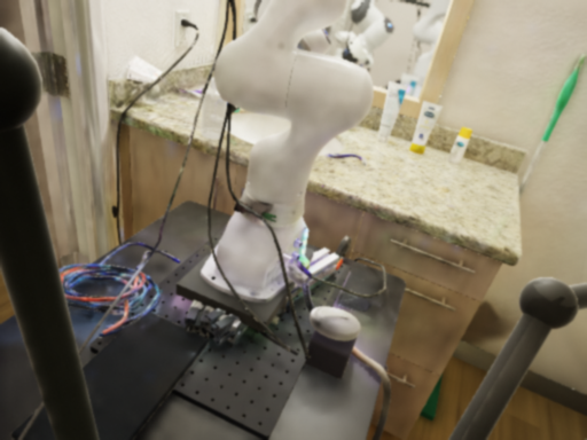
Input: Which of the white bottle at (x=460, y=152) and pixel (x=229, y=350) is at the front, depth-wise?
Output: pixel (x=229, y=350)
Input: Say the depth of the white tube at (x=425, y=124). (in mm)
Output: 1322 mm
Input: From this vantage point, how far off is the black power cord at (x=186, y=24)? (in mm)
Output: 1387 mm
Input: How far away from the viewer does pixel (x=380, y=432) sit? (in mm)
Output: 746 mm
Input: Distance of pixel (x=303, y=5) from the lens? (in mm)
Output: 588 mm
